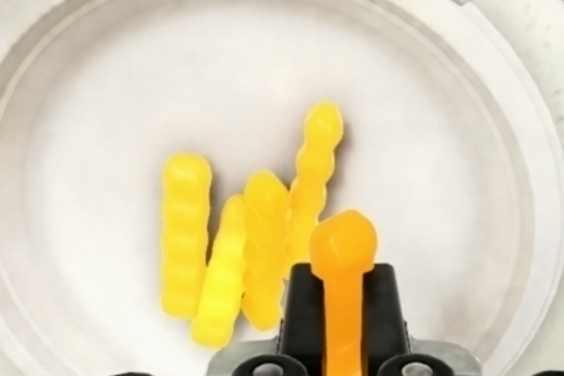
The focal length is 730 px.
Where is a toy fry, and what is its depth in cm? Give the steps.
Position in the image: (218, 299)
Endpoints: (207, 266), (242, 276)
Size in pixels = √((242 − 207)² + (276 − 266)²) = 36 px
Physical size ≈ 1.1 cm
Depth = focal length × physical size / size in pixels = 730 × 1.1 / 36 = 22.3 cm
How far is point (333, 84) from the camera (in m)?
0.20
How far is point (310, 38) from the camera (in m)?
0.19
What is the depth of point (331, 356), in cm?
15.1
